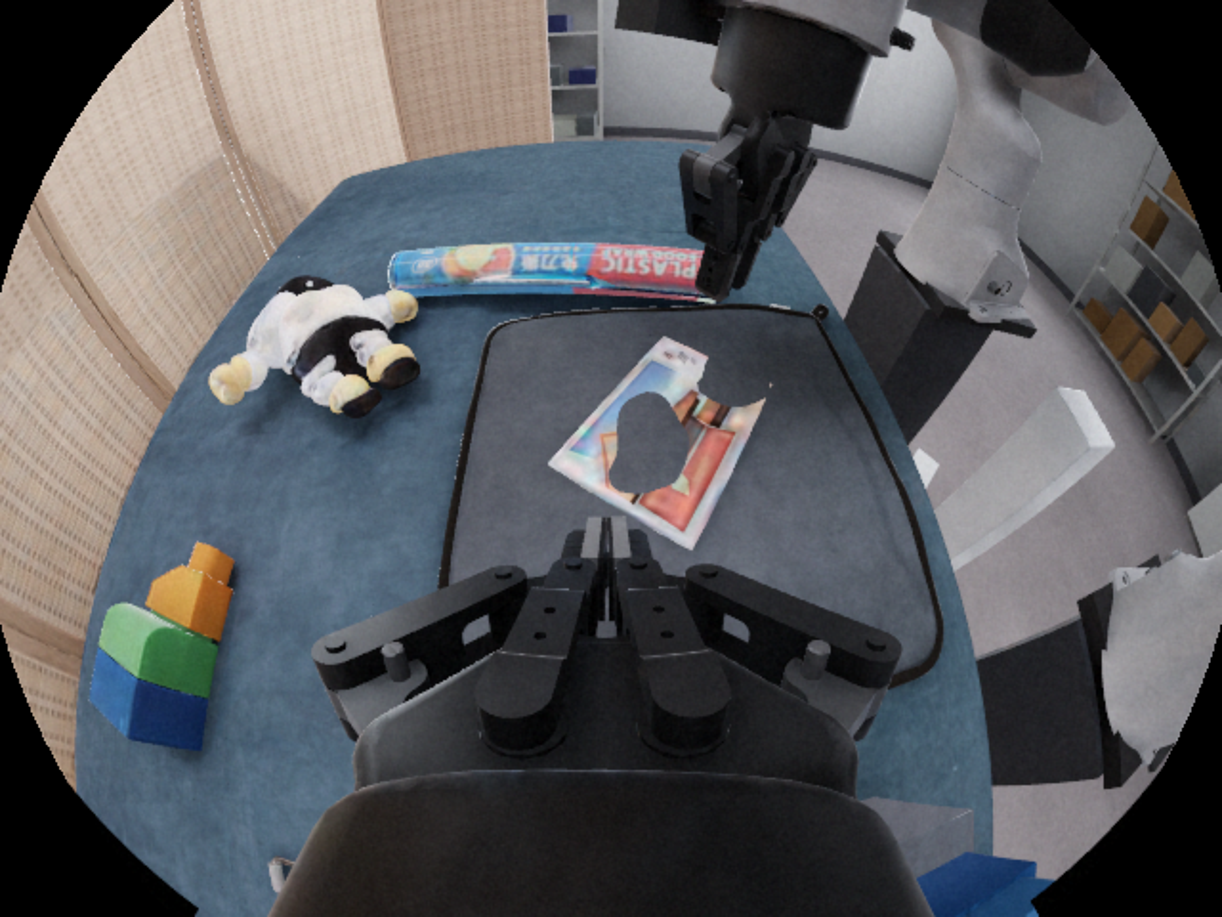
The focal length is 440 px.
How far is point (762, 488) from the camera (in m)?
0.25
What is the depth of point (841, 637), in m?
0.08
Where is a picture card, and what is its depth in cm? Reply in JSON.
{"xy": [663, 373], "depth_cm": 29.9}
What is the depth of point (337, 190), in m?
0.61
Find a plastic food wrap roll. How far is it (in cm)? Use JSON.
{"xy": [545, 270], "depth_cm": 33.0}
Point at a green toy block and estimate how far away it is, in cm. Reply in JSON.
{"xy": [151, 633], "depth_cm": 13.0}
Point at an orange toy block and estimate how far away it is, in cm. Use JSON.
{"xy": [201, 583], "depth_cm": 17.7}
